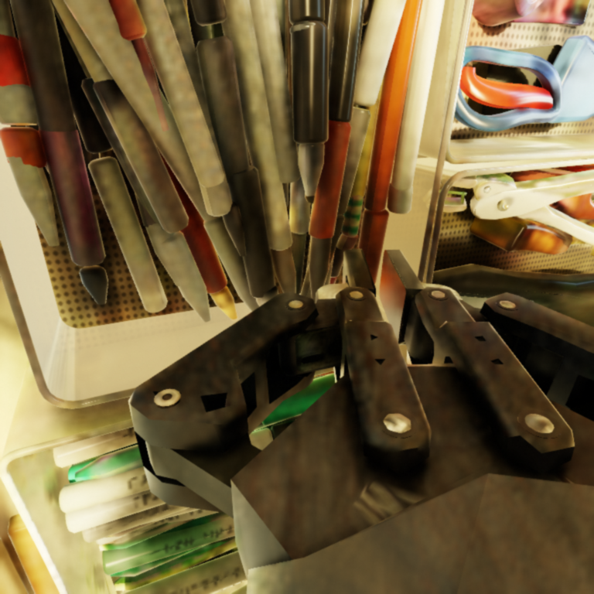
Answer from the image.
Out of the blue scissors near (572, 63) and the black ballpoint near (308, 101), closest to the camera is the black ballpoint.
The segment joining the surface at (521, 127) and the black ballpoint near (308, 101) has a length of 149 millimeters.
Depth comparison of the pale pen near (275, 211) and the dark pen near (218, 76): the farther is the pale pen.
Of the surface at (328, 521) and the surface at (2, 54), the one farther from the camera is the surface at (2, 54).
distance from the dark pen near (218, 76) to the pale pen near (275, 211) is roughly 46 millimeters
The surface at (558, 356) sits 118 millimeters from the camera.
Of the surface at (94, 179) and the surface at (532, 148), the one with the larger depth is the surface at (532, 148).
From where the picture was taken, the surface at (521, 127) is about 221 millimeters away.
